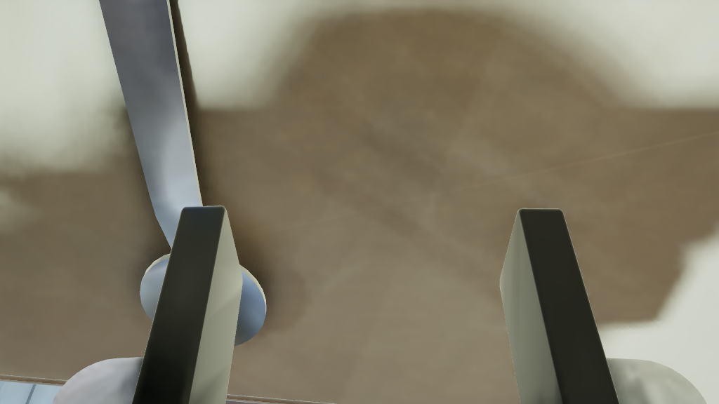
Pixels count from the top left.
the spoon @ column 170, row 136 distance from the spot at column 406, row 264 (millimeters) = 76
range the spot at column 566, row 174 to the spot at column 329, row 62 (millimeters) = 65
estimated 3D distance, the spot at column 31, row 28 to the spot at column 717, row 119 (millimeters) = 149
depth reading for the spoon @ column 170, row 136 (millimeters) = 133
